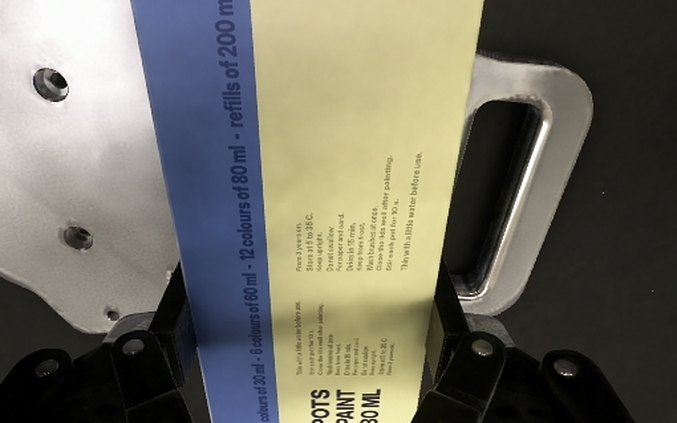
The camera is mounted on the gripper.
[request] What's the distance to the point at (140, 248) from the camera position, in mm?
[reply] about 222 millimetres
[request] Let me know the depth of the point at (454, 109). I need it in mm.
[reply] about 111 millimetres
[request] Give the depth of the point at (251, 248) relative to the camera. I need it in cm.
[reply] about 13.0 centimetres
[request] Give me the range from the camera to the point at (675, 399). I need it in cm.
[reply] about 31.1 centimetres
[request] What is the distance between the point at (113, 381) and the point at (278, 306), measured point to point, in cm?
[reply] about 4.6 centimetres
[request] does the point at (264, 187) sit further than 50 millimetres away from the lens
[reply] yes
